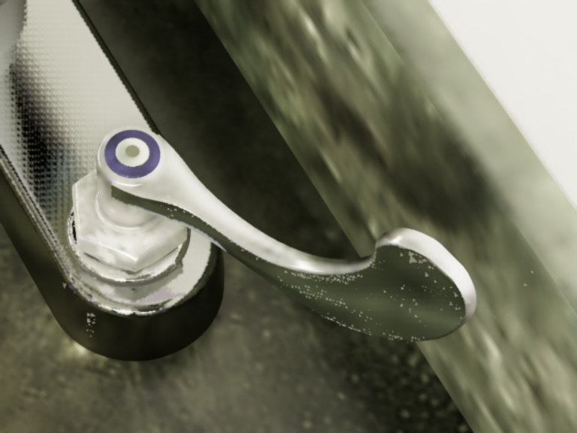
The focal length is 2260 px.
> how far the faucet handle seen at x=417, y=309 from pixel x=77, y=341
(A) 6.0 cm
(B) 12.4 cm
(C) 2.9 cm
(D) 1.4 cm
(B) 12.4 cm
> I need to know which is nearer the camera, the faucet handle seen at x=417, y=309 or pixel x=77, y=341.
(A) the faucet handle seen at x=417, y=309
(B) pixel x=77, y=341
(A) the faucet handle seen at x=417, y=309
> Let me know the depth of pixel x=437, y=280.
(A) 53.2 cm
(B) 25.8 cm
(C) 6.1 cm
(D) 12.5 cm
(A) 53.2 cm
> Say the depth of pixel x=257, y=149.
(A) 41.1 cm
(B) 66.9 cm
(B) 66.9 cm
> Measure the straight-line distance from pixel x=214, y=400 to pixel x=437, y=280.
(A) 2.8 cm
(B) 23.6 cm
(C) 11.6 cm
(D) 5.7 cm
(C) 11.6 cm
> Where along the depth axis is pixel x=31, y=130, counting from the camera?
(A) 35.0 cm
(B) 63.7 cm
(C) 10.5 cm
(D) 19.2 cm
(B) 63.7 cm
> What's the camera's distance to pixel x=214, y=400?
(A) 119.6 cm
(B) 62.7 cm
(B) 62.7 cm
